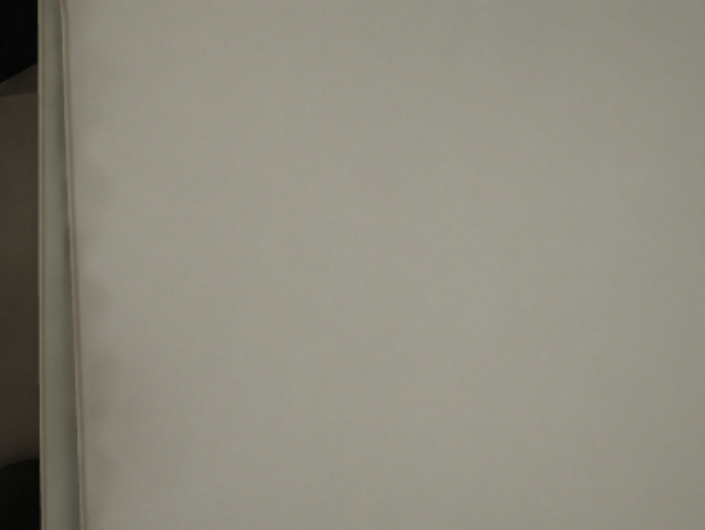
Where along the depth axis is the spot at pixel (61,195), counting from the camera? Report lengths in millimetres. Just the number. 155
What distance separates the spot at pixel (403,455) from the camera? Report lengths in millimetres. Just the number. 158
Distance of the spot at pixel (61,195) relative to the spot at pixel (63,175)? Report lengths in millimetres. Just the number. 3
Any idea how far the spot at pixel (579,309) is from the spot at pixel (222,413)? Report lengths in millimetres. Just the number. 52
